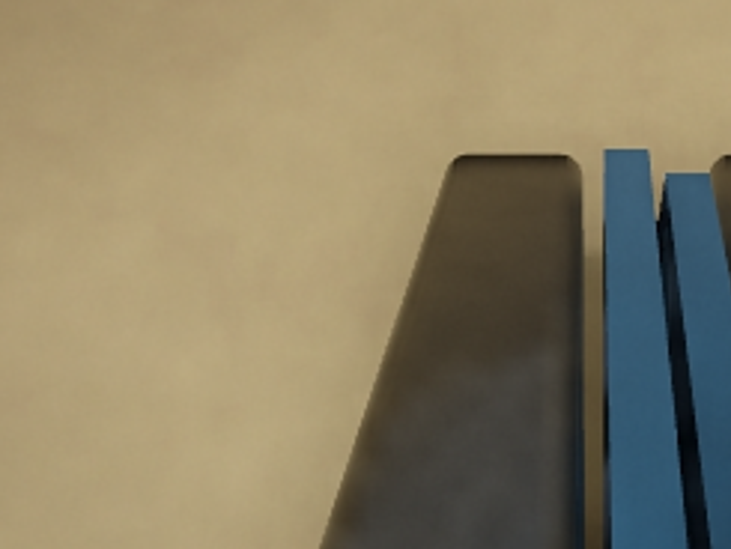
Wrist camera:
Guess how far point x=55, y=252 is from the lens.
A) 285 mm
B) 122 mm
C) 186 mm
-> B) 122 mm
Guess how far point x=311, y=28 is from the lens.
A) 262 mm
B) 131 mm
-> B) 131 mm
Guess how far point x=186, y=275 is from the lens.
A) 120 mm
B) 284 mm
C) 436 mm
D) 184 mm
-> A) 120 mm
Guess how far point x=76, y=514 is from the lens.
A) 69 mm
B) 110 mm
-> B) 110 mm
Guess how far point x=243, y=243 is from the lens.
A) 121 mm
B) 234 mm
-> A) 121 mm
Guess how far point x=446, y=96 is from the lens.
A) 217 mm
B) 43 mm
C) 127 mm
D) 74 mm
-> C) 127 mm
How far is point x=553, y=270 from me, looking through this camera?
A) 32 mm
B) 50 mm
C) 119 mm
D) 77 mm
-> D) 77 mm
